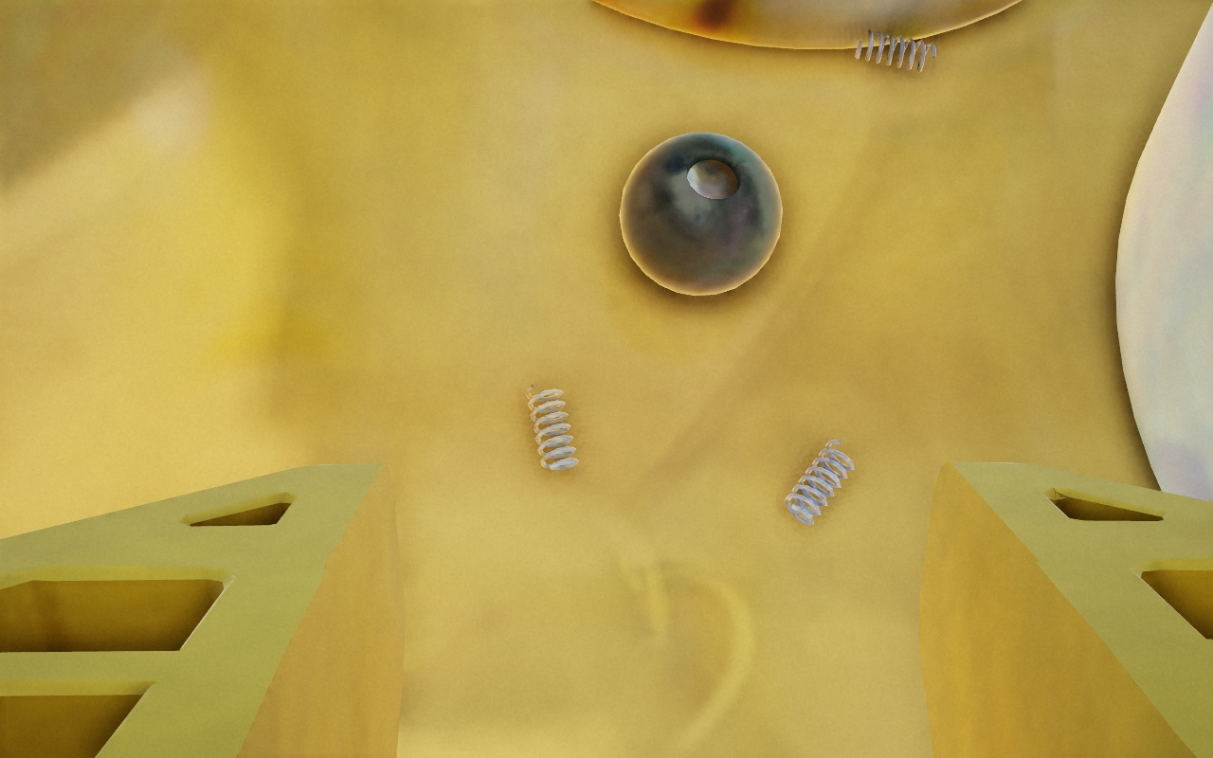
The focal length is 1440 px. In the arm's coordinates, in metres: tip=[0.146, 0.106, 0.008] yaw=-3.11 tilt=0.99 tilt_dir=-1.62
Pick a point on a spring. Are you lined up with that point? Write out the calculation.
Spring: at (901, 53)
Spot straight below the gripper: (571, 709)
Gap right in the image ≈ 0.041 m
Gap up in the image ≈ 0.081 m
Image right, in the arm's axes = (cos(yaw), sin(yaw)) = (cos(-3.11), sin(-3.11)) = (-1.000, -0.032)
Image up, in the arm's axes = (-sin(yaw), cos(yaw)) = (0.032, -1.000)
Move = gap right × image right + gap up × image up = 0.041 × (-1.000, -0.032) + 0.081 × (0.032, -1.000) = (-0.038, -0.082) m
Target = tip + move = (0.146, 0.106) + (-0.038, -0.082) = (0.108, 0.024) m
Distance to move = √((-0.038)² + (-0.082)²) = 0.090 m
Lined up (within 0.02 m)? 0.090 ≥ 0.02, so no
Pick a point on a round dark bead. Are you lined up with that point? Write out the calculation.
Round dark bead: at (723, 219)
Spot straight below the gripper: (571, 709)
Gap right in the image ≈ 0.015 m
Gap up in the image ≈ 0.049 m
Image right, in the arm's axes = (cos(yaw), sin(yaw)) = (cos(-3.11), sin(-3.11)) = (-1.000, -0.032)
Image up, in the arm's axes = (-sin(yaw), cos(yaw)) = (0.032, -1.000)
Move = gap right × image right + gap up × image up = 0.015 × (-1.000, -0.032) + 0.049 × (0.032, -1.000) = (-0.013, -0.049) m
Target = tip + move = (0.146, 0.106) + (-0.013, -0.049) = (0.133, 0.057) m
Distance to move = √((-0.013)² + (-0.049)²) = 0.051 m
Lined up (within 0.02 m)? 0.051 ≥ 0.02, so no
